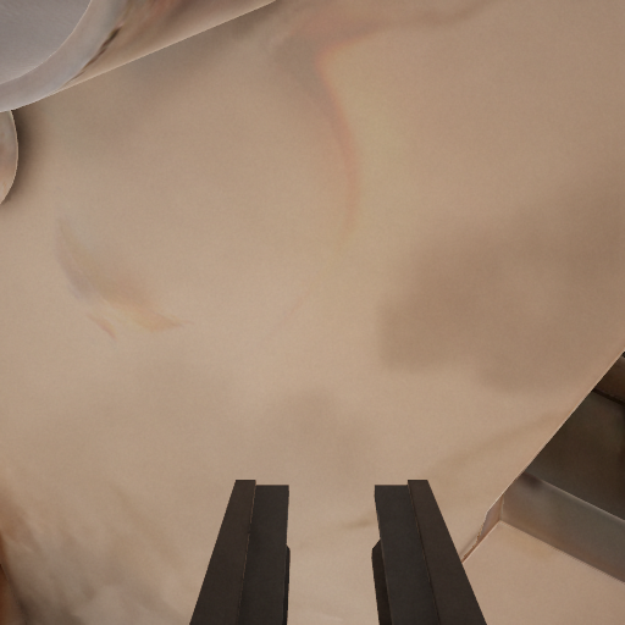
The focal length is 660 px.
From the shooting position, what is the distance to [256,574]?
12.3 cm

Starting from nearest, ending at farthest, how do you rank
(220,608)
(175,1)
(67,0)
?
1. (175,1)
2. (220,608)
3. (67,0)

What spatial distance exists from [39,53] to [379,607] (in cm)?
12.6

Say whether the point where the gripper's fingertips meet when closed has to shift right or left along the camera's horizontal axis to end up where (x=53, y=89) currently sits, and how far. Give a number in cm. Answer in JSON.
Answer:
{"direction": "left", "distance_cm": 4.0}

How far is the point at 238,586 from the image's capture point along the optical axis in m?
0.119

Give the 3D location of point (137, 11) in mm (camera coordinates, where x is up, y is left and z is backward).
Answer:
(39, 23, -86)

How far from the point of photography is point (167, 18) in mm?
98

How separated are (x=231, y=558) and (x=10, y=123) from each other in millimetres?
156

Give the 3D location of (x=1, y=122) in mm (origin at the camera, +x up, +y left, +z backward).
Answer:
(59, 96, -205)

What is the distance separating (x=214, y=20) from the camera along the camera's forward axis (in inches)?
4.84

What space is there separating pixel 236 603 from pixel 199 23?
10.2 centimetres

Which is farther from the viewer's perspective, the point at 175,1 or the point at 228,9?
the point at 228,9

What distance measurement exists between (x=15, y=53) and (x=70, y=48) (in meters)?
0.038

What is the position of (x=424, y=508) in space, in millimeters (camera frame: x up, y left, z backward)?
(-41, -24, -140)

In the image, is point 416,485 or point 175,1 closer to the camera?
point 175,1

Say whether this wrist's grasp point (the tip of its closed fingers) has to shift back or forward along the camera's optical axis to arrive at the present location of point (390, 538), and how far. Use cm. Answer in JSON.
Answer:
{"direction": "back", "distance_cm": 1.9}

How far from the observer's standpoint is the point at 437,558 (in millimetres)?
126

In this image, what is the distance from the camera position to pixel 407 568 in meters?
0.125

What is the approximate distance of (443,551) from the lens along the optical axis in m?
0.128

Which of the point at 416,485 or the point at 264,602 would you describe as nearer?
the point at 264,602

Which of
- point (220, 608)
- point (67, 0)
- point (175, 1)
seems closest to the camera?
point (175, 1)

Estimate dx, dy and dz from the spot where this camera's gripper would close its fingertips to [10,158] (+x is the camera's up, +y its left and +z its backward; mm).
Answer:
(99, 102, -62)

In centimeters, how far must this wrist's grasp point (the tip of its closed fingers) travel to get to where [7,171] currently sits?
15.5

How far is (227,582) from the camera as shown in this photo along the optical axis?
120 millimetres

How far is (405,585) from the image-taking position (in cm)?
12.1
